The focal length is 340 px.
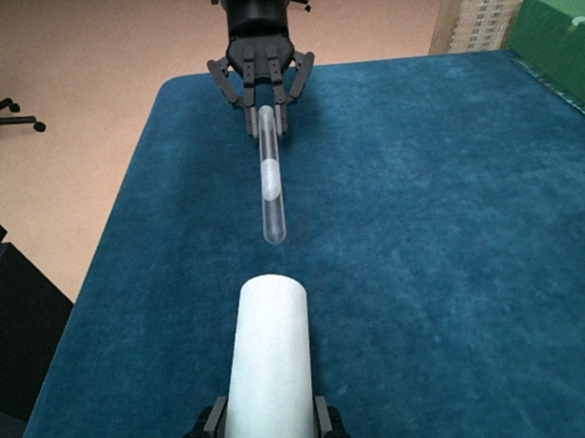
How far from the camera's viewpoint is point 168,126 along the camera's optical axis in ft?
1.628

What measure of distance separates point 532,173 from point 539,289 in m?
0.161

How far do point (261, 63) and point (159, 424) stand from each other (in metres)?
0.374

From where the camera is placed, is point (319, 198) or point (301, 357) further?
point (319, 198)

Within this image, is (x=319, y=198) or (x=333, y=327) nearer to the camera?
(x=333, y=327)

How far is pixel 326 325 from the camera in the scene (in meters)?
0.280

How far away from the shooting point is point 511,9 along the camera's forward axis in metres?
0.608

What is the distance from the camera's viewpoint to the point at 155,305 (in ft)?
0.981

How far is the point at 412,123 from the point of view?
0.471 metres

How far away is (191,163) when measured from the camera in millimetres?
435

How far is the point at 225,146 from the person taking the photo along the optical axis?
455 millimetres

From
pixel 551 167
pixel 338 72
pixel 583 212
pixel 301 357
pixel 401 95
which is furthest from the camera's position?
pixel 338 72

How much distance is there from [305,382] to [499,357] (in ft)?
0.538

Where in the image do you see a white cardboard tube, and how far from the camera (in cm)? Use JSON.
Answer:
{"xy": [269, 408], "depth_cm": 16.5}

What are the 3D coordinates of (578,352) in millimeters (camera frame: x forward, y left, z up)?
(258, -211, -99)

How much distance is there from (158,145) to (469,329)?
0.419 m

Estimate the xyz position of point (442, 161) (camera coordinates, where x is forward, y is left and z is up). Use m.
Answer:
(0.414, -0.180, 0.070)

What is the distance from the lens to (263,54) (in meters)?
0.409

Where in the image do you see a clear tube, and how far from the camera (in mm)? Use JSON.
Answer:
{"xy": [273, 230], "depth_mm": 300}
